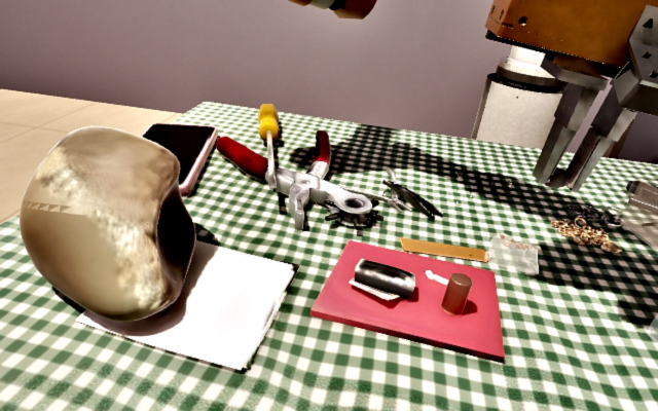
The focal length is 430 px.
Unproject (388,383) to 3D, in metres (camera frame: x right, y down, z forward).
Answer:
(0.034, 0.104, 0.249)

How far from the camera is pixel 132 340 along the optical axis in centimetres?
26.1

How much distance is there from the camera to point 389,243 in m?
0.38

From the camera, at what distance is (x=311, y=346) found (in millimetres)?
268

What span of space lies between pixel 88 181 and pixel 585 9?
11.50 inches

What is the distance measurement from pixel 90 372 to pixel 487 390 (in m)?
0.23

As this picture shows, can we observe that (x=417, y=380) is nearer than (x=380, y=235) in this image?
Yes

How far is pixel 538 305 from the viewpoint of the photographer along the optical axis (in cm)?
31.8

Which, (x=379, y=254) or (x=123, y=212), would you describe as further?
(x=379, y=254)

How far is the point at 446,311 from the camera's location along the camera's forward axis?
29.3 centimetres

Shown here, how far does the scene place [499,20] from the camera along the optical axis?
9.32 inches

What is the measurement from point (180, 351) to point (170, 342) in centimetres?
1.1

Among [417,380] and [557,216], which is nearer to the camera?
[417,380]

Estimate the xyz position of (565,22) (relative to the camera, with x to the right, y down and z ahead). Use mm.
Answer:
(124, -96, 224)

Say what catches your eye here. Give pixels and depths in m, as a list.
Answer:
- red handled hole punch pliers [290, 183]: 0.420 m
- small clear plastic bag [519, 258]: 0.361 m
- brown stone [76, 211]: 0.248 m
- yellow handled screwdriver [264, 113]: 0.567 m

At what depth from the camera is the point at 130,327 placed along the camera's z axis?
0.27 m

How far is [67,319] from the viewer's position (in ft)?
0.89
